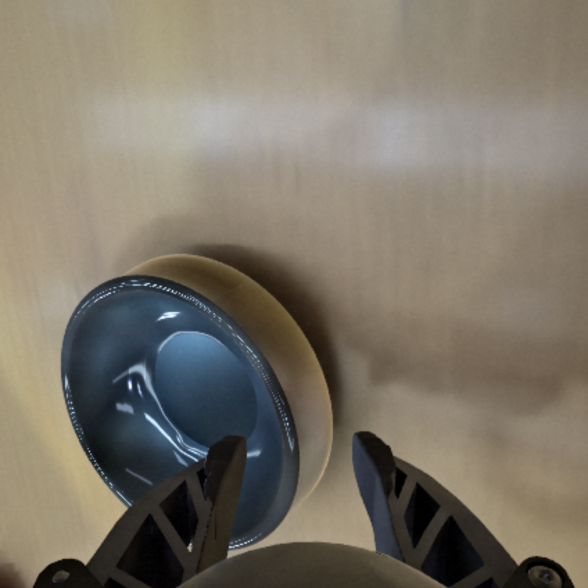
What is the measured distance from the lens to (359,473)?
159mm

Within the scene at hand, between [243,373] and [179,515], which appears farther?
[243,373]

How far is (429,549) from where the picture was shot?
0.114m

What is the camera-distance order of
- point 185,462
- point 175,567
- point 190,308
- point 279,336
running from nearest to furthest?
point 175,567 < point 279,336 < point 190,308 < point 185,462

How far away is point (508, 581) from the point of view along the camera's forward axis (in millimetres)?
99

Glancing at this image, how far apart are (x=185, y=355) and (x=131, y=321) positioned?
0.071 feet

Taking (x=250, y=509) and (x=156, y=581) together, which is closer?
(x=156, y=581)

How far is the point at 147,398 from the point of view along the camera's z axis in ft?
0.732

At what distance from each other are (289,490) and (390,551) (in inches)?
2.22

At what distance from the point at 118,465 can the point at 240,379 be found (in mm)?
61

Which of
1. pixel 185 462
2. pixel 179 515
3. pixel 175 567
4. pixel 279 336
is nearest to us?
pixel 175 567

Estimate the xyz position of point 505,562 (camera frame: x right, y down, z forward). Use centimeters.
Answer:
(3.8, 4.9, 11.1)

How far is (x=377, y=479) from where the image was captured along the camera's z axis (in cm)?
13.9

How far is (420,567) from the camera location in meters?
0.110

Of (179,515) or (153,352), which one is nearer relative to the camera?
(179,515)

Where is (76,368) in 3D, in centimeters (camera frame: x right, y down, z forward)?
(-7.4, 2.5, 21.2)

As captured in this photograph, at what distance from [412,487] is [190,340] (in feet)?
0.315

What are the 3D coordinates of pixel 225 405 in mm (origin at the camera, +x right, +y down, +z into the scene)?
(-23, 37, 205)

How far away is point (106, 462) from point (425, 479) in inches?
5.00

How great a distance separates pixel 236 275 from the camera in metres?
0.183

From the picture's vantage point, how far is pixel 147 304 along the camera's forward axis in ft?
0.658

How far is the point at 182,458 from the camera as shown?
0.222 m

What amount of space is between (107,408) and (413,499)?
127mm
